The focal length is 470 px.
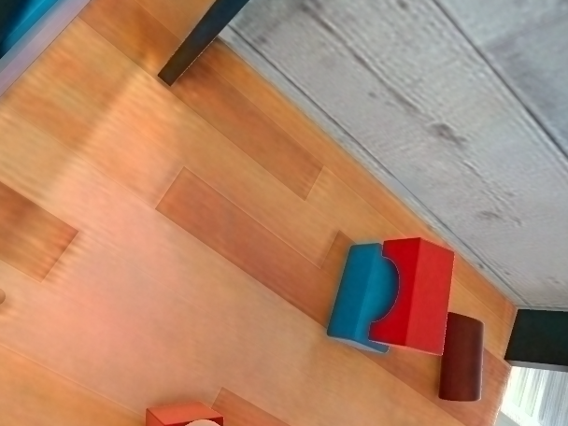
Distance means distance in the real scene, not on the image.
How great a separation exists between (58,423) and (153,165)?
131 mm

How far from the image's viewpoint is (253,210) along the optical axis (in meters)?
0.277

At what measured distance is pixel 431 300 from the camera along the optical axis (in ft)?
0.857

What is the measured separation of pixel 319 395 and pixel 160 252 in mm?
132

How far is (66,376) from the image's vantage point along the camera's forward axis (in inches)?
8.49

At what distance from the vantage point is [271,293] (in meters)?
0.277

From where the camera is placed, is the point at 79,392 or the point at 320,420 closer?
the point at 79,392

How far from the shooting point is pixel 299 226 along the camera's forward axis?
293 millimetres

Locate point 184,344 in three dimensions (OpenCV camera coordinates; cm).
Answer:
(-5.3, 6.9, 24.6)

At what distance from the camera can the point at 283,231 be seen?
286 millimetres

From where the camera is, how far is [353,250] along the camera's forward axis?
0.304m

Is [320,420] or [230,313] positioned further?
[320,420]

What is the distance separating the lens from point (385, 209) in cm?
33.2

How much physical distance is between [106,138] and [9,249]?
0.229 ft

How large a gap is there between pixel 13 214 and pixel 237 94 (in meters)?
0.138

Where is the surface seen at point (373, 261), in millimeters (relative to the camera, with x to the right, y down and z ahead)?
(54, 29, 284)

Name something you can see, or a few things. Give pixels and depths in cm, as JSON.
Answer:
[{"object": "red block", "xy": [408, 325], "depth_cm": 25.0}, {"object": "brown cylinder", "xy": [452, 362], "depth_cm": 32.4}, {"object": "red cube", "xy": [169, 418], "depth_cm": 21.4}]

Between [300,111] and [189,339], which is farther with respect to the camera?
[300,111]
